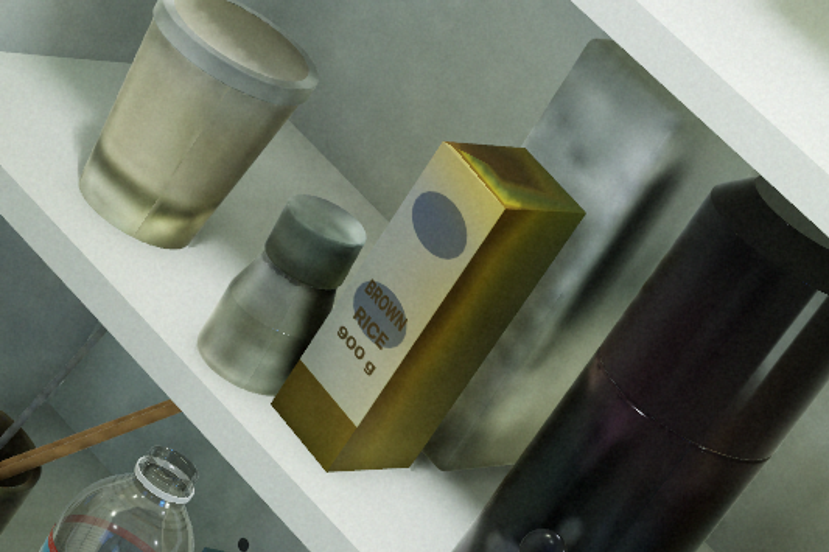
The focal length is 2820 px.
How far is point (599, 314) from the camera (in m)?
1.280
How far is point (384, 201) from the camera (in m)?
1.481
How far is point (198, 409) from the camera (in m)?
1.232
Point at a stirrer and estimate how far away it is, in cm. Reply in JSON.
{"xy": [97, 437], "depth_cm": 138.9}
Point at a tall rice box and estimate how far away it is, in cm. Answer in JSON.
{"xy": [388, 370], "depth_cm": 120.3}
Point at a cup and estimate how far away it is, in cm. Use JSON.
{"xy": [181, 143], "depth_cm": 127.7}
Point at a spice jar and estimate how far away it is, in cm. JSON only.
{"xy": [294, 268], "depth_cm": 122.2}
